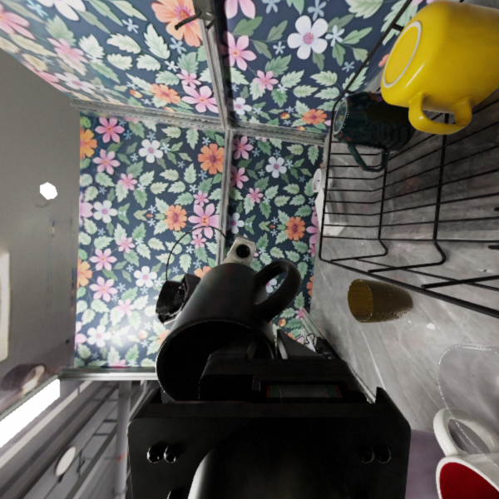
How far would the fingers have to move in a straight line to touch the yellow cup @ (440, 63)?
A. 31.0 cm
B. 6.4 cm
C. 10.8 cm
D. 18.3 cm

A

Which direction, left or right, aligns the end effector with the brown glass cup @ (395, 300)?
A. left
B. right

B

